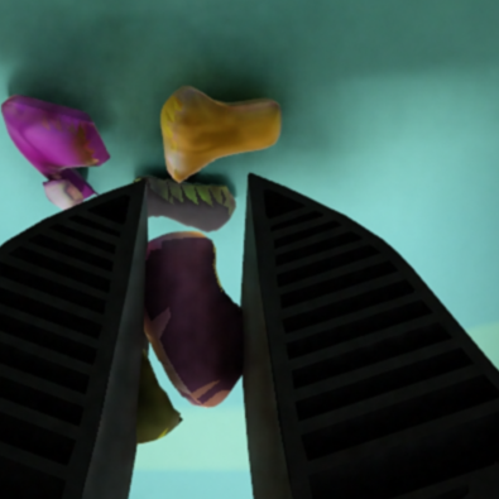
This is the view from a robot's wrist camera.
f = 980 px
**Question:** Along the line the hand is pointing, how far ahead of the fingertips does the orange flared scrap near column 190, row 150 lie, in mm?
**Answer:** About 39mm, forward only.

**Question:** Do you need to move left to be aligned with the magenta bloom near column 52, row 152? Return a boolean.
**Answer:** True

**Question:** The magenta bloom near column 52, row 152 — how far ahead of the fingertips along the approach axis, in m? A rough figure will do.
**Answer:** Around 0.04m to go.

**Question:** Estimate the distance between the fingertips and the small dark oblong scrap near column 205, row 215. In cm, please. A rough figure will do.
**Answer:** Around 5cm to the small dark oblong scrap near column 205, row 215.

